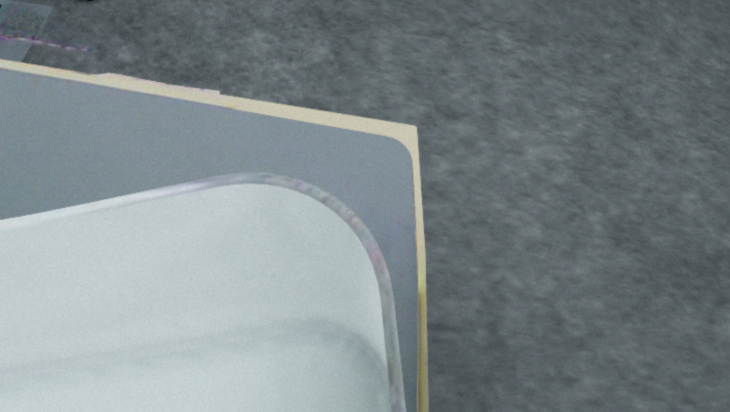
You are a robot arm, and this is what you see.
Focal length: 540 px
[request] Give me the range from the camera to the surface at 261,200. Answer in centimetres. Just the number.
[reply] 15.5
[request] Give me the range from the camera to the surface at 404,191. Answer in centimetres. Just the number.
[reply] 43.7
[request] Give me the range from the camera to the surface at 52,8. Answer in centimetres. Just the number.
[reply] 158.8
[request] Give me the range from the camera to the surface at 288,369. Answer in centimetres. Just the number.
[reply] 20.9
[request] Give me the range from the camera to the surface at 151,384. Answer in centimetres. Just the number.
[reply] 21.6
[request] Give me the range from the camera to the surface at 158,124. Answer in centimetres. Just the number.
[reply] 43.0
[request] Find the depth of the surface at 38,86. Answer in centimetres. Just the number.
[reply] 43.0
